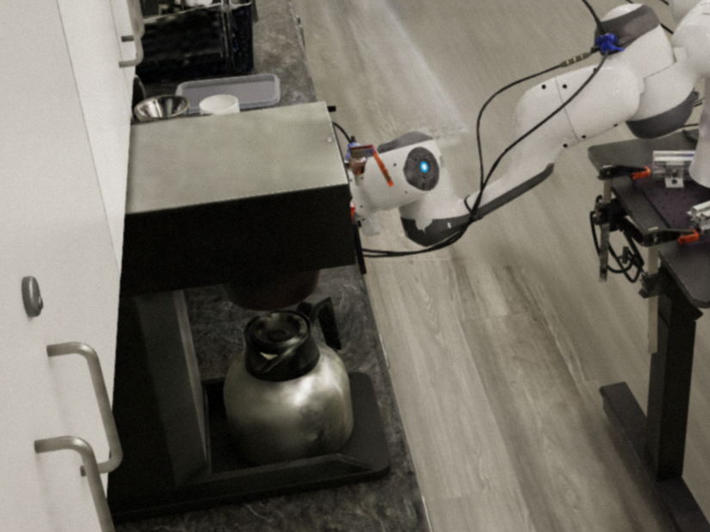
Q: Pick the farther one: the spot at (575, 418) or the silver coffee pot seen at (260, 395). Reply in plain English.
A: The farther one is the spot at (575, 418).
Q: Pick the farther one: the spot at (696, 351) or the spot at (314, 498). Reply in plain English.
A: The farther one is the spot at (696, 351).
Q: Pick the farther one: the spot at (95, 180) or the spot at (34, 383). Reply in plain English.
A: The farther one is the spot at (95, 180).
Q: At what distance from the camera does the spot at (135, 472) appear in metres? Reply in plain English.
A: Approximately 1.48 metres.
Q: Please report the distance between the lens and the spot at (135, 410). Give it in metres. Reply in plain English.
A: Approximately 1.43 metres.
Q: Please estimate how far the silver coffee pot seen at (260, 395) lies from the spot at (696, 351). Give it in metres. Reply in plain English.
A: Around 1.89 metres.
